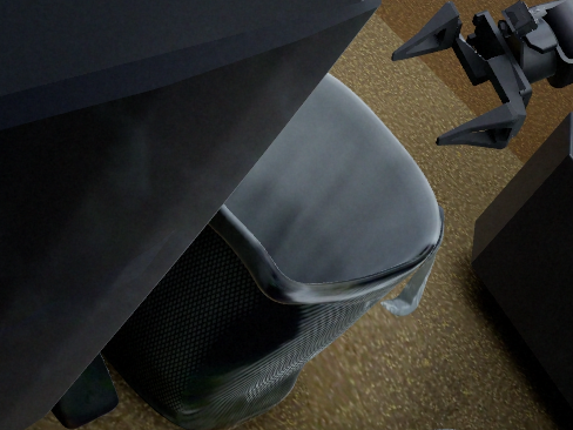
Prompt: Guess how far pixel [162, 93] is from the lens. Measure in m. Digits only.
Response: 1.01

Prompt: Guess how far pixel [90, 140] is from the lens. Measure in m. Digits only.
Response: 1.00

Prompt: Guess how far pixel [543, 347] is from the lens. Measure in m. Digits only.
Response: 1.88

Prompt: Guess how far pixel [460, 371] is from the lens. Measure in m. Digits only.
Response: 1.87

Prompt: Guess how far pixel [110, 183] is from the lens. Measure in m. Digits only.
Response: 1.08

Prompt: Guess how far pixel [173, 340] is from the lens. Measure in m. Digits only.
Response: 1.52

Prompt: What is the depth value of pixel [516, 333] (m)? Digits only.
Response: 1.98

